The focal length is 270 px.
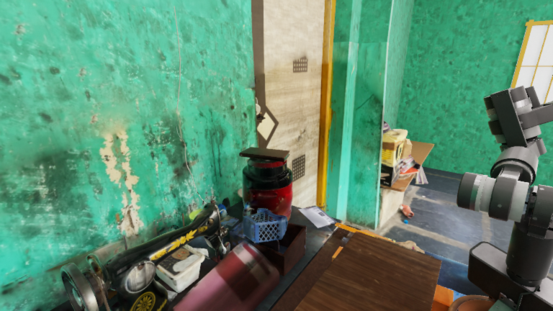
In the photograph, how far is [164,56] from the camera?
0.861m

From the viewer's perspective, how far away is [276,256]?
2.561 feet

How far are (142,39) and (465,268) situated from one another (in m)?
1.200

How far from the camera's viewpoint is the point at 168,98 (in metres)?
0.894

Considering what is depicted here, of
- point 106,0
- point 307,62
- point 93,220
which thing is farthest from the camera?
point 307,62

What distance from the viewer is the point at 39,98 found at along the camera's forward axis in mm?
630

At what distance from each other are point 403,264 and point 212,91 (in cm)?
85.5

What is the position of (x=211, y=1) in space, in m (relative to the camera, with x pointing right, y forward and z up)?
(-0.238, 0.967, 0.561)

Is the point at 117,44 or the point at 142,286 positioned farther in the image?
the point at 117,44

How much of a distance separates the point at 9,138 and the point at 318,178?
1898 millimetres

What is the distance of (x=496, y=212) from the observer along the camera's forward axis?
0.366 meters

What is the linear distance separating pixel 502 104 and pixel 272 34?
1157 mm

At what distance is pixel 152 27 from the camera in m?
0.815

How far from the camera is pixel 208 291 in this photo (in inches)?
26.48

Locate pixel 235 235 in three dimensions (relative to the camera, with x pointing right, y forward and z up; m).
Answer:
(-0.135, 0.865, -0.262)

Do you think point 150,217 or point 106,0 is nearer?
point 106,0

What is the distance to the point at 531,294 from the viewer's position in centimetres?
39.6

